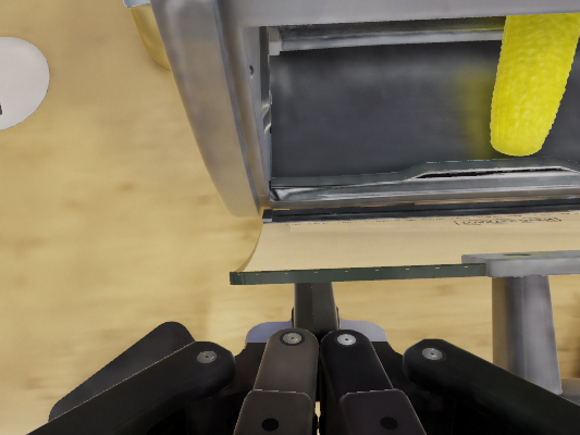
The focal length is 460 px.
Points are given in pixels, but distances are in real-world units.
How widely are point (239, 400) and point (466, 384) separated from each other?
4.6 centimetres

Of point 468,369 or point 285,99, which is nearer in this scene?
point 468,369

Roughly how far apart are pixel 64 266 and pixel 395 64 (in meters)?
0.296

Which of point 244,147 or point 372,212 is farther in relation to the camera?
point 372,212

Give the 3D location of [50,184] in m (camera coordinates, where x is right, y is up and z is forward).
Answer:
(-0.198, 0.027, 0.383)

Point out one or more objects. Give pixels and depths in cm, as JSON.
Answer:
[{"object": "yellow corn", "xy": [537, 70], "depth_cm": 26.9}]

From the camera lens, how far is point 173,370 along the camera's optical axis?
95 mm

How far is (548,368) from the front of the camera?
12.9cm

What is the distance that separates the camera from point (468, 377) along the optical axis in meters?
0.091

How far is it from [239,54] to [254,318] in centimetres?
22.8

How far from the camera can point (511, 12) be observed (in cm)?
15.9

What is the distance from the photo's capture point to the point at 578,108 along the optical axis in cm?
31.6

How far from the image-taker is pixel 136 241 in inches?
14.53

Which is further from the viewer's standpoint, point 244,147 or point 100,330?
point 100,330

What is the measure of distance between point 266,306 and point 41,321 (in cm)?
17.2

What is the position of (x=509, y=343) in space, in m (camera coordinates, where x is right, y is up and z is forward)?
(0.064, -0.036, 0.132)

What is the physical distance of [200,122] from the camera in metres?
0.194

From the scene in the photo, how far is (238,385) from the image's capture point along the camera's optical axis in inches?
3.86
